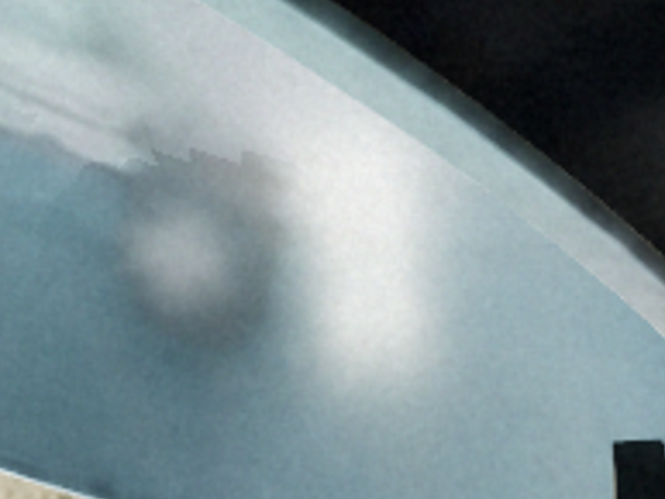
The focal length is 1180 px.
In the actual world, the spot at pixel 232,438 is how far from the spot at pixel 91,304? A rough figure will do.

2 inches

In the actual world, the spot at pixel 353,166 is how far from the spot at pixel 621,328? A rough figure will do.

4 inches

In the actual world, the spot at pixel 136,407 is how far from the spot at pixel 646,67? A rough figure will do.

10 inches

the spot at pixel 621,328 further from lens than the spot at pixel 559,43
Yes or no?

yes

